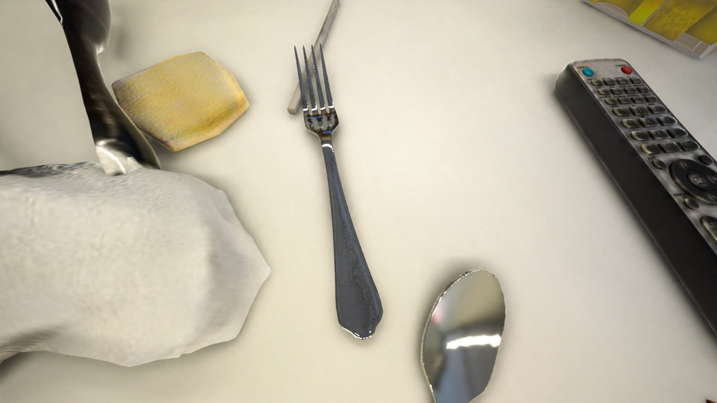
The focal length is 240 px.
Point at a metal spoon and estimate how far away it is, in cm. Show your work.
Position in the image: (476, 332)
Edges: (425, 326), (499, 345)
Size in pixels = √((499 - 425)² + (345 - 326)²) = 76 px
Physical size ≈ 3.4 cm
Depth = focal length · physical size / size in pixels = 240 · 3.4 / 76 = 10.7 cm
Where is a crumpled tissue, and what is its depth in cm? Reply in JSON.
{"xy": [61, 234], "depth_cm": 8.9}
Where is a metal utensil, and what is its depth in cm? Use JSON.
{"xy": [365, 310], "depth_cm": 11.5}
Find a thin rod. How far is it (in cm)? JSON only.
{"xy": [319, 39], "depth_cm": 19.2}
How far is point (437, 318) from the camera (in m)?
0.11
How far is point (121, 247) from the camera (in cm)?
9.2
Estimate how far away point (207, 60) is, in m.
0.17
